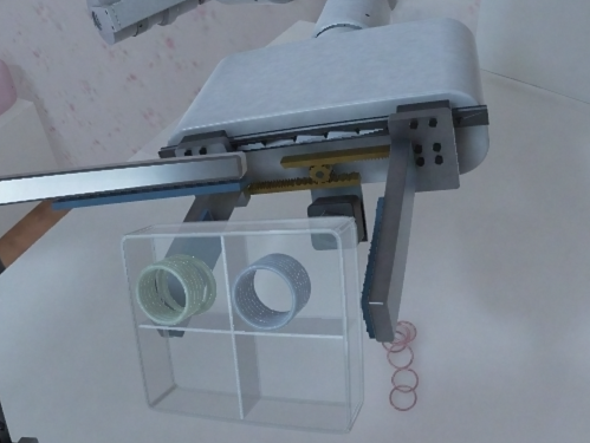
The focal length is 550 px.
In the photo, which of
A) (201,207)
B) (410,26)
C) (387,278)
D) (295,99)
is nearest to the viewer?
(387,278)

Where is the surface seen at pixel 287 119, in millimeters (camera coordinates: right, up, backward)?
(-3, 47, -252)

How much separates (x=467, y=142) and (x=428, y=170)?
0.023 meters

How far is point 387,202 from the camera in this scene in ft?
0.651

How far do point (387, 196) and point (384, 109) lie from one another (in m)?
0.054

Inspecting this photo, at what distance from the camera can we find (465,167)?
24.7 cm

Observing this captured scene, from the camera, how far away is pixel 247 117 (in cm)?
25.6

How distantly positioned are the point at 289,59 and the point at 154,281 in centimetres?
16.6

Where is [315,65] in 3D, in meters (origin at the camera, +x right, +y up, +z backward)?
(0.012, 0.081, -0.281)

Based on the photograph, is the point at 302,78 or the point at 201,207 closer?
the point at 201,207

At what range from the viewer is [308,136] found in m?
0.251

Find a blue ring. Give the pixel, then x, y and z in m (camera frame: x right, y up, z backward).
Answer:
[296, 294], at (0.000, -0.021, -0.155)

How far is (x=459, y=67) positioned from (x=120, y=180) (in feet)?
0.557

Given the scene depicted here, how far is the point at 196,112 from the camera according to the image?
277 mm

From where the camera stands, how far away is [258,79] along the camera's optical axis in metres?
0.287

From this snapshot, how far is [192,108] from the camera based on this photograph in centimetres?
28.6

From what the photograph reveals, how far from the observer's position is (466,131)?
0.235m

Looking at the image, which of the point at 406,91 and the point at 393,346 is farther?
the point at 393,346
